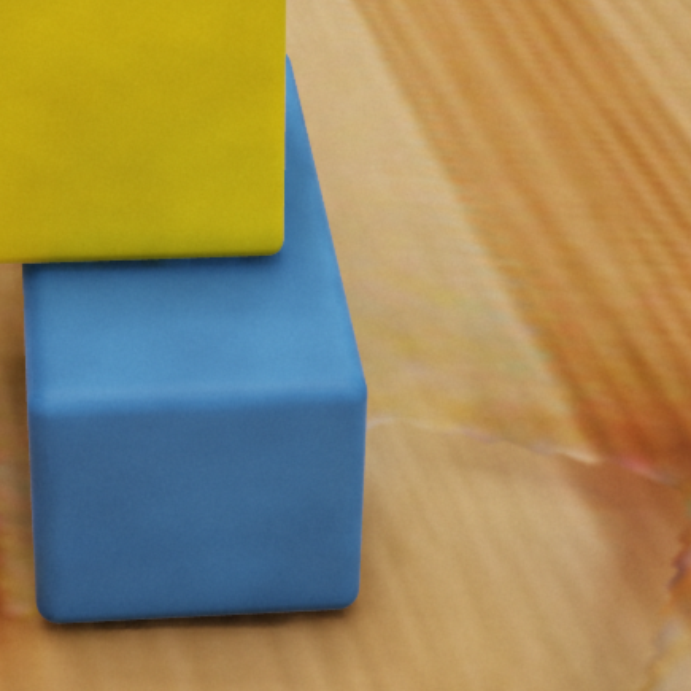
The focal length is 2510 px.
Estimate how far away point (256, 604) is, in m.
0.229
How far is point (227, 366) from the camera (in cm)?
22.0
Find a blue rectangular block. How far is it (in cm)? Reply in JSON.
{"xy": [138, 436], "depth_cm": 21.9}
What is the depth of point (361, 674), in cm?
22.6
